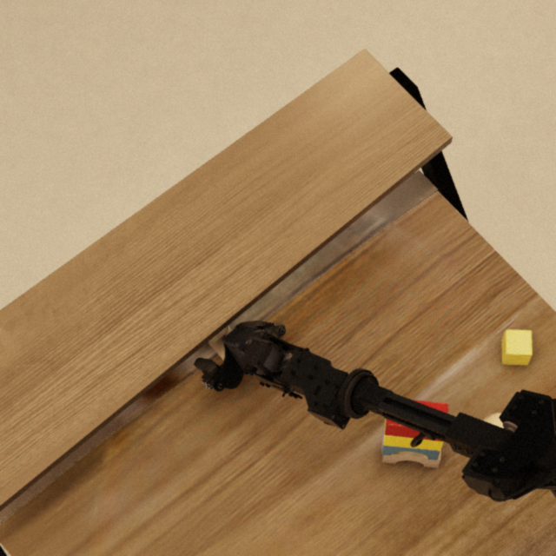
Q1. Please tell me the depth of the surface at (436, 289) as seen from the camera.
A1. Approx. 2.08 m

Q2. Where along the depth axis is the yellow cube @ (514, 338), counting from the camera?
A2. Approx. 2.03 m

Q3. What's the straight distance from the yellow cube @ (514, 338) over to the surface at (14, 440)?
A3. Approx. 0.56 m

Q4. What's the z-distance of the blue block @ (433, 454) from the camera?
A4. Approx. 1.95 m

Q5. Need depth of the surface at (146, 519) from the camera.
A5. Approx. 1.96 m

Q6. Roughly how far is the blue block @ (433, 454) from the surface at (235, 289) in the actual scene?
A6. Approx. 0.27 m

